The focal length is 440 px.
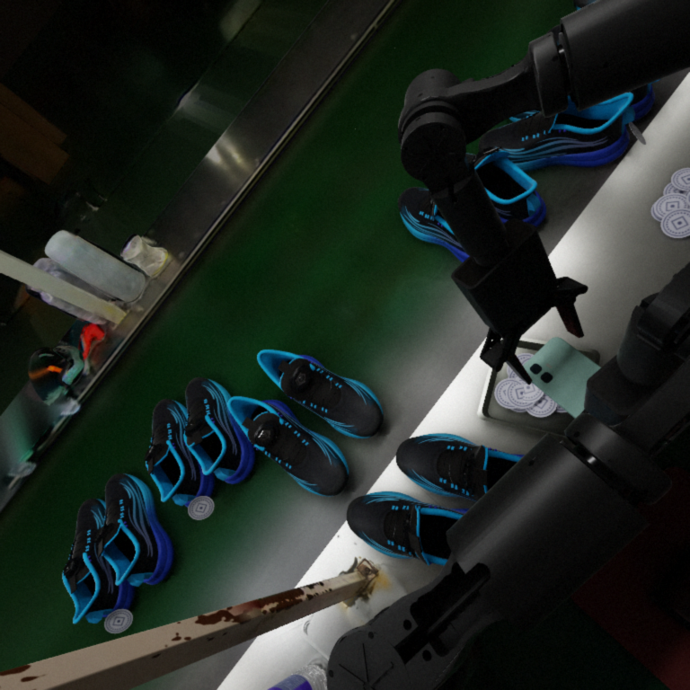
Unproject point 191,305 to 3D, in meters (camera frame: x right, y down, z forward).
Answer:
(-0.401, -0.102, 1.158)

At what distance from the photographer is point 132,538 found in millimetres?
877

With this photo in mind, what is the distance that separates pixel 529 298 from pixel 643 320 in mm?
245

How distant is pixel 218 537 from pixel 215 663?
213mm

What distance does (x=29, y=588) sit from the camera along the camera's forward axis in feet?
3.476

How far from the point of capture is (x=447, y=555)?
27.38 inches

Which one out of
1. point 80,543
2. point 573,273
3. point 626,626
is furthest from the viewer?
point 626,626

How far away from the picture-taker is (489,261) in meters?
0.472

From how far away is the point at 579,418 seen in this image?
0.893ft

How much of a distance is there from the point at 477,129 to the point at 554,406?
47.8 cm

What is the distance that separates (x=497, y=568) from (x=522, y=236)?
0.343 metres

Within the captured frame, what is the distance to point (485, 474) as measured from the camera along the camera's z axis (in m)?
0.594

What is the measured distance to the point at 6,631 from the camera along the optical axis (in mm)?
1044

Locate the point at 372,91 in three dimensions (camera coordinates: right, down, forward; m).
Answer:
(0.071, -0.661, 1.152)

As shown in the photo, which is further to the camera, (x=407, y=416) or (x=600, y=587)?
(x=600, y=587)

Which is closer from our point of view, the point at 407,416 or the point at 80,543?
the point at 407,416

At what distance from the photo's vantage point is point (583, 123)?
2.764ft
